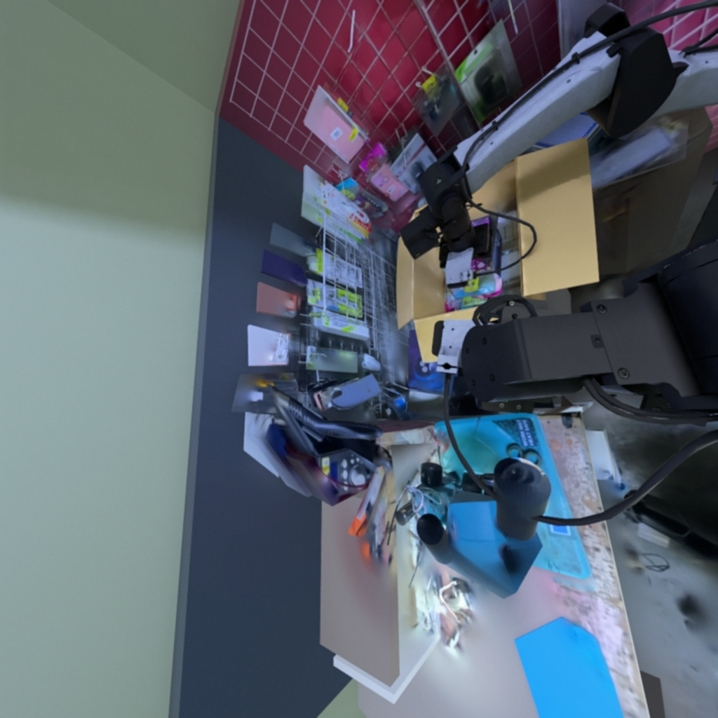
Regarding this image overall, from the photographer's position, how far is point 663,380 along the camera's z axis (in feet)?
0.41

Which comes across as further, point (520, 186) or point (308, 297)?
point (308, 297)

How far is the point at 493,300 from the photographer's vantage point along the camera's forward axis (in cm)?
19.2

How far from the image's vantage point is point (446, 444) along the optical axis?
660mm

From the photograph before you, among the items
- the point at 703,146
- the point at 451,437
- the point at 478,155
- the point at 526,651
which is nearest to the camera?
the point at 451,437

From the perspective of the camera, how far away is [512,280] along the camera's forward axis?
1.937 ft

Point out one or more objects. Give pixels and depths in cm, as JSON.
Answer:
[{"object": "blue sheet", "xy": [559, 647], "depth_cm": 46.3}, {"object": "hanging mouse pack", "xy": [491, 69], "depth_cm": 61.8}]

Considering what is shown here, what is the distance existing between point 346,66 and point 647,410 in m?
0.96

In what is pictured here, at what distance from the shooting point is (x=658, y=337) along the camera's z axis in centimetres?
13.0

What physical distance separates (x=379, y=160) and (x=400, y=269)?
44.0 cm

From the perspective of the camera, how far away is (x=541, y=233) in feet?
1.43

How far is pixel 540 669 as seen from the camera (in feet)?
1.58

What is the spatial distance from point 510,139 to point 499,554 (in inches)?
22.32

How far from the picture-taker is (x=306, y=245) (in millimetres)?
688

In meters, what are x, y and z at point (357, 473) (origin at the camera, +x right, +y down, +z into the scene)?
(-0.004, 0.240, 0.482)

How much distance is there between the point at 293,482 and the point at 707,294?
563mm

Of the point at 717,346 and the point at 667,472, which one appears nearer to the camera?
the point at 717,346

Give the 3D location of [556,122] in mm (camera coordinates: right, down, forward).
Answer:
(277, -332, 323)
